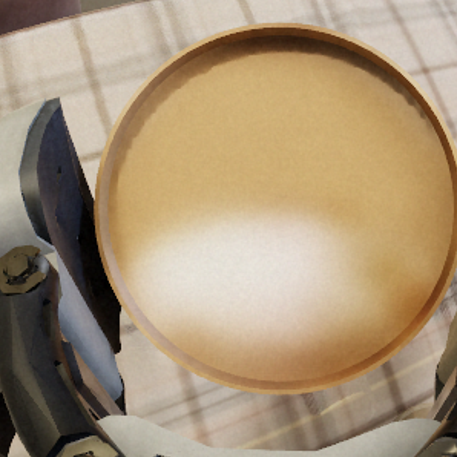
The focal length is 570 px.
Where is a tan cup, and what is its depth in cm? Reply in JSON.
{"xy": [236, 197], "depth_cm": 11.3}
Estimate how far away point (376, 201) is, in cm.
11.2
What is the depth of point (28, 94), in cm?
29.6
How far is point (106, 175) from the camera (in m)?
0.111
